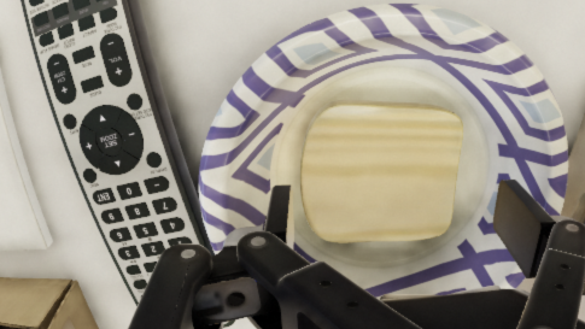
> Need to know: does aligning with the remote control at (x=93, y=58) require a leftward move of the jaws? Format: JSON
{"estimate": true}
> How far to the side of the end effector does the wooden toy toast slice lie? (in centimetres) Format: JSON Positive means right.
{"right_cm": -1.1}
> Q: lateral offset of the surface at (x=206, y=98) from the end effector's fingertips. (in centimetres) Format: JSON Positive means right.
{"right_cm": -7.7}
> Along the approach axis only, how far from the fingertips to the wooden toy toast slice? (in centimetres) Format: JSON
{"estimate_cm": 1.7}
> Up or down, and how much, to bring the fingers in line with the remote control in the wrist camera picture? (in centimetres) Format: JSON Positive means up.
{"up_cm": 5.7}
